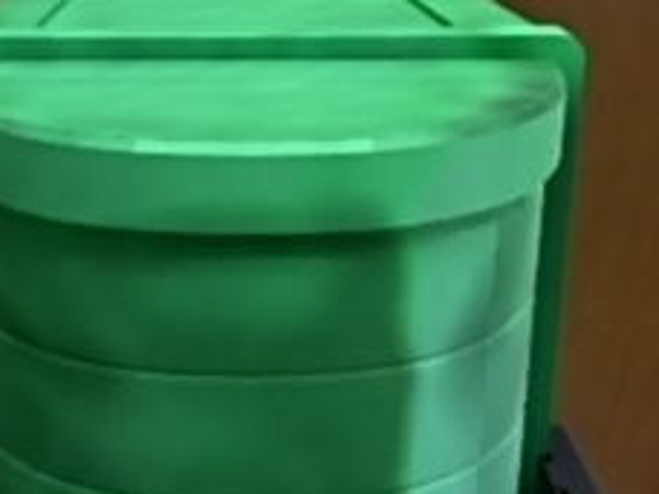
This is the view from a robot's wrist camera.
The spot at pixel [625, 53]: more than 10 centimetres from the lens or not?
yep
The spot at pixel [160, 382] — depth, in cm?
15.1 centimetres
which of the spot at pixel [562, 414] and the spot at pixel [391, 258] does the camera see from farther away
the spot at pixel [562, 414]
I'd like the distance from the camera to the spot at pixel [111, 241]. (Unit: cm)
14.7 centimetres
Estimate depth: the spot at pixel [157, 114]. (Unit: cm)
15.1 centimetres
